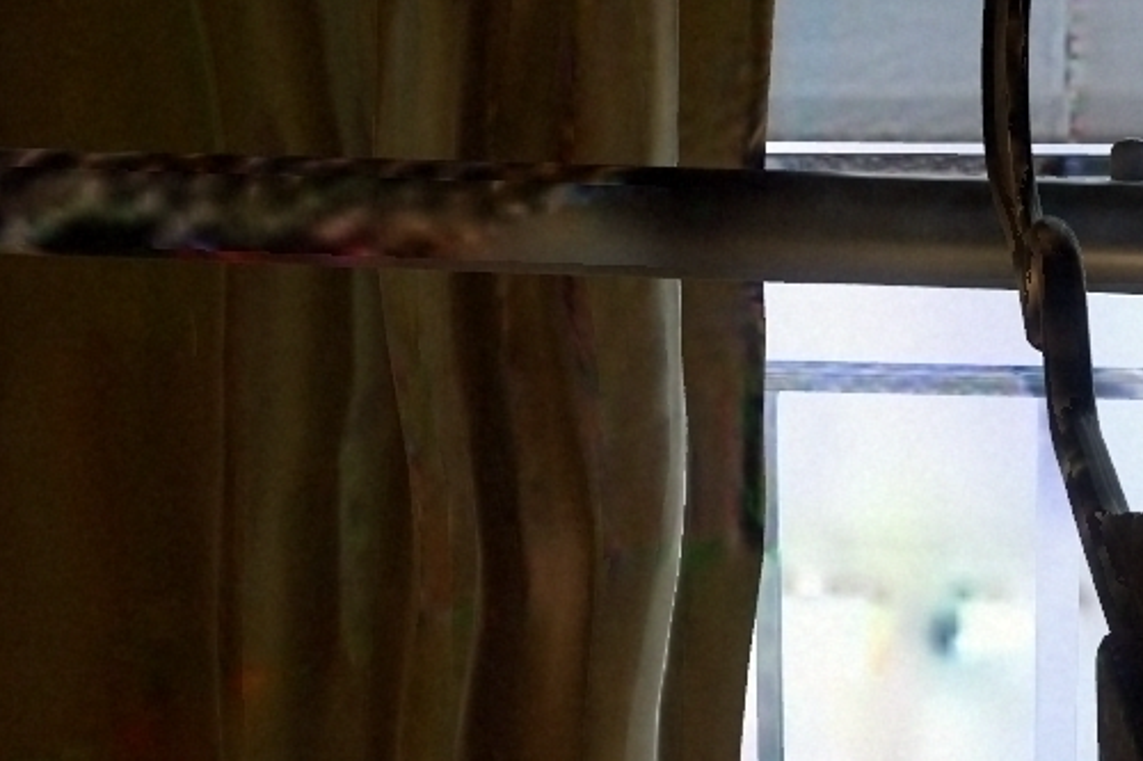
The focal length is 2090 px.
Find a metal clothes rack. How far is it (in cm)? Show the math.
Position in the image: (867, 241)
Edges: (500, 271), (505, 162)
Size in pixels = sqrt((505 - 500)^2 + (271 - 162)^2) = 109 px
Real size: about 2.2 cm
Distance = focal length * real size / size in pixels = 2090 * 2.2 / 109 = 42.2 cm
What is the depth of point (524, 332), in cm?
128.9
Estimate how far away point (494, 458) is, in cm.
127.8
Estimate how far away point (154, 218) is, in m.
0.42
